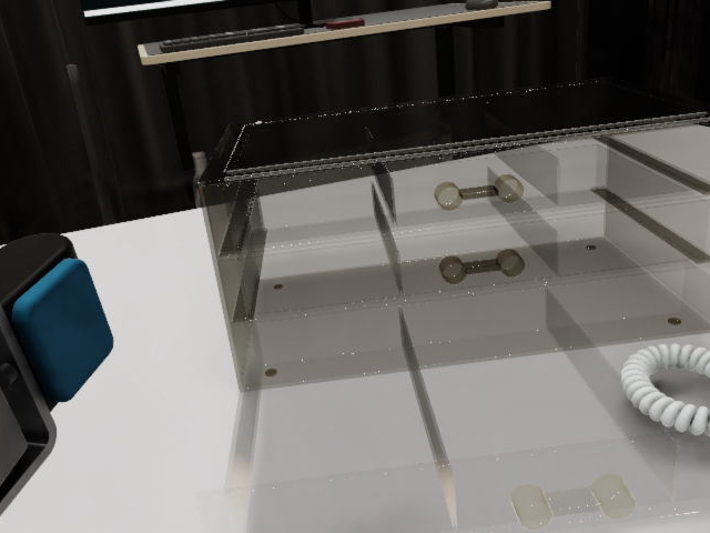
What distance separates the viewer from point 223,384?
0.323m

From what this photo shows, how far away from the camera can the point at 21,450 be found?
0.360ft

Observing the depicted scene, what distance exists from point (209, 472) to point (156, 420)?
0.166 ft

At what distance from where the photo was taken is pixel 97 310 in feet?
0.405

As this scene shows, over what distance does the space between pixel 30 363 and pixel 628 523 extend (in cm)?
19.4

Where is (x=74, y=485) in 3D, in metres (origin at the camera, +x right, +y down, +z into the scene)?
(-0.113, 0.089, 0.264)

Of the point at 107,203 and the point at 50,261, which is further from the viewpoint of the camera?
the point at 107,203

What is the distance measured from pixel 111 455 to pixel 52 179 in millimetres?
1814

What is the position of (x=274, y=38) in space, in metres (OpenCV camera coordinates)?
(-0.170, -0.481, 1.384)

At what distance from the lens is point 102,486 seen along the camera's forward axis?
10.31 inches

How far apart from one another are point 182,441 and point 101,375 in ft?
0.278

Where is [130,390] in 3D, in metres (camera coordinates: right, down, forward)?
(-0.112, 0.062, 0.327)

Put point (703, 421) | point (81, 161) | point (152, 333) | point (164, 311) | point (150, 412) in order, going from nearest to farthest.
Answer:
point (703, 421) → point (150, 412) → point (152, 333) → point (164, 311) → point (81, 161)

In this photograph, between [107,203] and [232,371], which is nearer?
[232,371]

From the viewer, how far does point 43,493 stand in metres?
0.262

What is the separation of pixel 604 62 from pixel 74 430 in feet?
6.182

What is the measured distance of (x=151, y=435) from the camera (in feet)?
0.952

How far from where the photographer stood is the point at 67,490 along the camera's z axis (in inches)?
10.32

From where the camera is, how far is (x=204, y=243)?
0.515m

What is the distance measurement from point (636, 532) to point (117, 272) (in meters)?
0.382

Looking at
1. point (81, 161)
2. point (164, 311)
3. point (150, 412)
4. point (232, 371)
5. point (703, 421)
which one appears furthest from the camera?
point (81, 161)

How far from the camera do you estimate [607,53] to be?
185.5 centimetres
